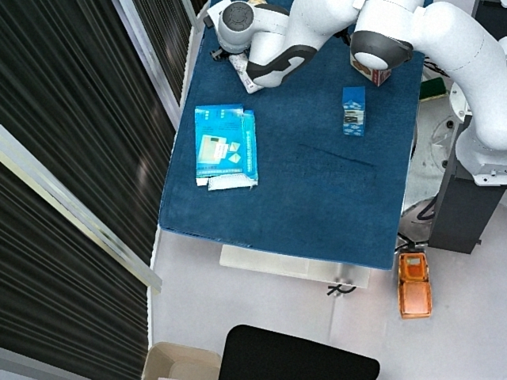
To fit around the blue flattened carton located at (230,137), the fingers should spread 16 cm.
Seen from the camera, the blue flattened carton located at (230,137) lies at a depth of 210 cm.
